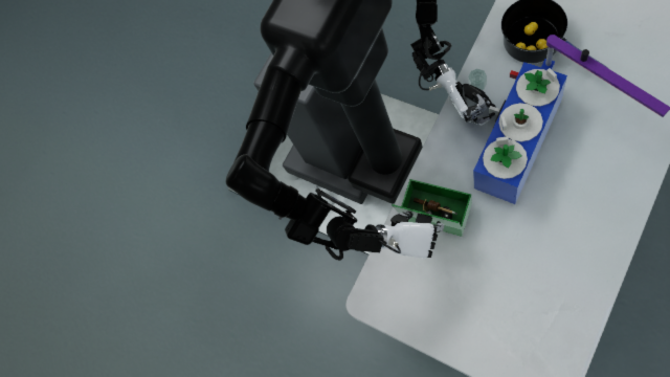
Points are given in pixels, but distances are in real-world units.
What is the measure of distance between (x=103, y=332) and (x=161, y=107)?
1020mm

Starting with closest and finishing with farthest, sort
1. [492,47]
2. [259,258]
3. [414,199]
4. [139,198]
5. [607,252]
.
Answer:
[607,252]
[414,199]
[492,47]
[259,258]
[139,198]

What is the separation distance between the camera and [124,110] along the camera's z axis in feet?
9.747

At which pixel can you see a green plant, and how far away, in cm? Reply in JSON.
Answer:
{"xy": [537, 85], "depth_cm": 160.0}

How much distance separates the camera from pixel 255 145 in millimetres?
1332

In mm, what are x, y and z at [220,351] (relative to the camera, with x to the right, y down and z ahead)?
(-441, 626, 2470)

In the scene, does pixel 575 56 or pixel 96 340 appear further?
pixel 96 340

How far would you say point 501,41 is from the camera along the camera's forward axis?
1.847 metres

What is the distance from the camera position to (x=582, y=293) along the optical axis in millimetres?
1560

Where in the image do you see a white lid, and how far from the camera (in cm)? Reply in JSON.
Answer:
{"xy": [512, 127], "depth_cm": 160.5}

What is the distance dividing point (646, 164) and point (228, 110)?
5.824 feet

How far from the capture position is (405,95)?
268.6 cm

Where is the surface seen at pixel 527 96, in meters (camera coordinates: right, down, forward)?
(0.486, -0.232, 1.625)

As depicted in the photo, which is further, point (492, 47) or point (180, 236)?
point (180, 236)

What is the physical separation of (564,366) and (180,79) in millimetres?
2130

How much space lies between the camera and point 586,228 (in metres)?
1.612

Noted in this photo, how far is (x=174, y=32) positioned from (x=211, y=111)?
0.499 metres

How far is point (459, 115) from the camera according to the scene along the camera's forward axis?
5.885 feet

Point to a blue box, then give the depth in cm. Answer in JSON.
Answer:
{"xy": [501, 187], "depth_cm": 160.6}

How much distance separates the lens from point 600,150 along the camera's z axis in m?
1.674
